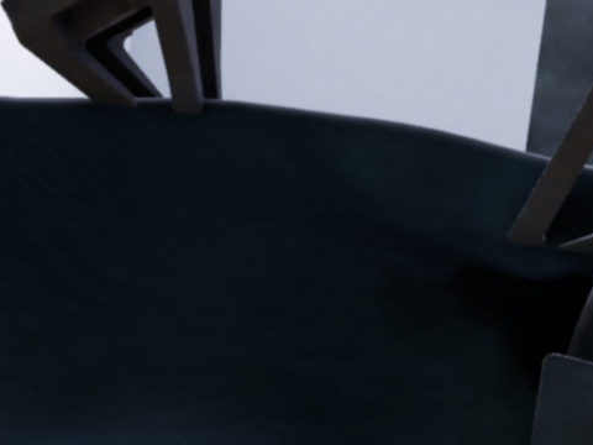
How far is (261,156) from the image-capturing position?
0.490 m

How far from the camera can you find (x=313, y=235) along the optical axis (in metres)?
0.461

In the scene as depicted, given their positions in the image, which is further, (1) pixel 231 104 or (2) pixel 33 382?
(1) pixel 231 104

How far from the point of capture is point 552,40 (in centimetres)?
73.6

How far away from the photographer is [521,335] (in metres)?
0.419

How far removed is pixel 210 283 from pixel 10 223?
0.247ft

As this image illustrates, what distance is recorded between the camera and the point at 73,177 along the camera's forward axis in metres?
0.486

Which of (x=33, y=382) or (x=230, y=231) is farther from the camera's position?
(x=230, y=231)

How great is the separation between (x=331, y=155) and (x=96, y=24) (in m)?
0.100

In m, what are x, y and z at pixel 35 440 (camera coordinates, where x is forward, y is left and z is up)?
(0.421, 0.080, -0.067)

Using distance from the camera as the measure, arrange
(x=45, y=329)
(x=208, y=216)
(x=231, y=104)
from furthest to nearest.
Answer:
(x=231, y=104) > (x=208, y=216) > (x=45, y=329)

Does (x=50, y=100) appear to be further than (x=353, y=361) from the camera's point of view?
Yes

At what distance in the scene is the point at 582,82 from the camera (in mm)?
731

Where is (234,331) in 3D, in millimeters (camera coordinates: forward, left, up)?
(435, 20, -35)

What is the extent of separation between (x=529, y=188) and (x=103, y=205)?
0.146 m

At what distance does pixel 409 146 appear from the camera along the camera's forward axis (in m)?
0.479

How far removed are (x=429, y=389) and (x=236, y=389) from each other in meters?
0.058

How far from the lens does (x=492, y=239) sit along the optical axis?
1.476 feet

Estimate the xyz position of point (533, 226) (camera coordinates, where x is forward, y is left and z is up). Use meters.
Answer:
(0.444, -0.076, -0.001)

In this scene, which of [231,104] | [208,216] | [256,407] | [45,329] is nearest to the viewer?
[256,407]

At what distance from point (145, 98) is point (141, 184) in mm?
42

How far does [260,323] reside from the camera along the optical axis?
436 millimetres

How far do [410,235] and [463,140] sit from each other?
45 mm
